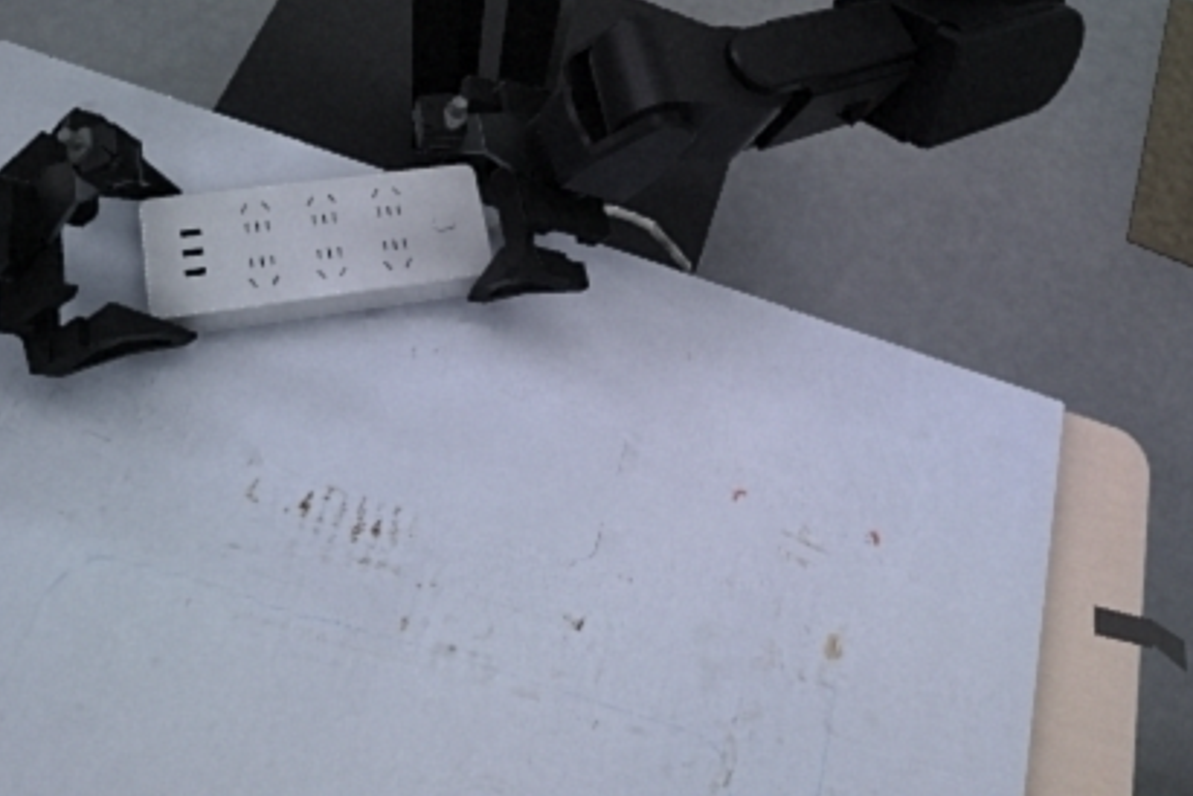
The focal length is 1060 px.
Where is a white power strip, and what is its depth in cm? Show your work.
Location: (230, 233)
Opposite edges: (314, 180), (329, 313)
Apparent span = √((329 − 314)² + (313 − 180)²) = 134 px
Physical span ≈ 9.0 cm
Distance from the camera = focal length × physical span ÷ apparent span = 1060 × 9.0 ÷ 134 = 71.2 cm
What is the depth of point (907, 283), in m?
1.65
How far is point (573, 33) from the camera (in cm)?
139.9
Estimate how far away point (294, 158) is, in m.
0.74
